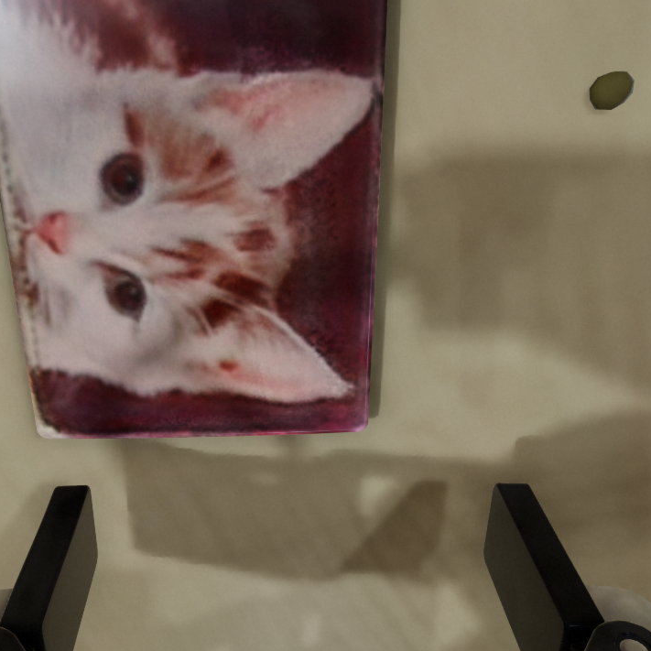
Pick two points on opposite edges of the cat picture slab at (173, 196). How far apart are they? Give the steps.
Real size ≈ 7.5 cm
Endpoints: (0, 200), (379, 193)
Apparent size = √((379 − 0)² + (200 − 193)²) = 379 px
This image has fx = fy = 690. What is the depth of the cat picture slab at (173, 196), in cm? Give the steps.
Depth = focal length × real size ÷ apparent size = 690 × 7.5 ÷ 379 = 13.7 cm
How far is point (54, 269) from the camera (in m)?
0.142
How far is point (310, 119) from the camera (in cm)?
13.1
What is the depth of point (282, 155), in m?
0.133
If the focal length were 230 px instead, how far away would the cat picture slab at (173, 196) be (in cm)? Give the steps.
Depth = focal length × real size ÷ apparent size = 230 × 7.5 ÷ 379 = 4.6 cm
